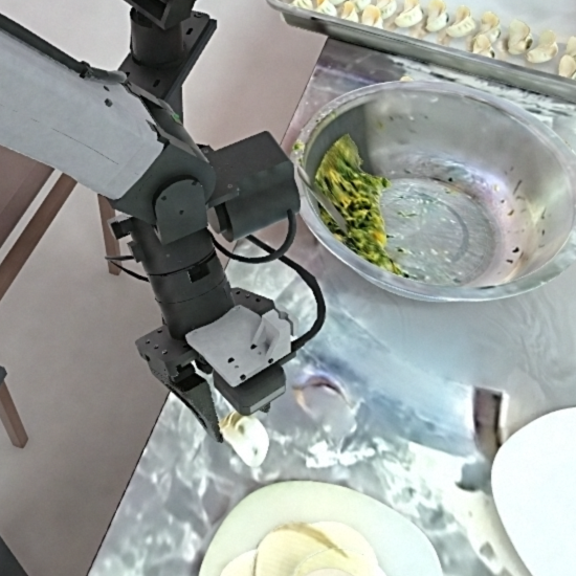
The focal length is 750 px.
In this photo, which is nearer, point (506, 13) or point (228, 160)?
point (228, 160)

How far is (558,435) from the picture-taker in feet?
2.229

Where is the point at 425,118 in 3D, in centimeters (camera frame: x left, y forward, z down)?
(-15.0, 84.4, -18.9)

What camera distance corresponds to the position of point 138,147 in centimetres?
43.9

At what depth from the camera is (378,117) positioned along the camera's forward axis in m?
0.832

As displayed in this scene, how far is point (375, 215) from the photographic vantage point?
80.6 centimetres

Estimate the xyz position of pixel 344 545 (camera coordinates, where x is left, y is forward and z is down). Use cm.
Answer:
(-4.2, 61.2, 20.3)

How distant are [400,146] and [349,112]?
8.2cm

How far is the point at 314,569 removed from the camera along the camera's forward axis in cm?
59.0

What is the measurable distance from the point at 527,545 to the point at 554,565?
0.025m

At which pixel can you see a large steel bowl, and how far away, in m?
(468, 147), 0.847 m

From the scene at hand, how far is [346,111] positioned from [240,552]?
458 millimetres

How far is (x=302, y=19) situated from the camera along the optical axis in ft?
3.249

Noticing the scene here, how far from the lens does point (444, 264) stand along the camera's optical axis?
789 millimetres

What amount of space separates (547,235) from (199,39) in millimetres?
492

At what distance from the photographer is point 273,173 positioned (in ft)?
1.801
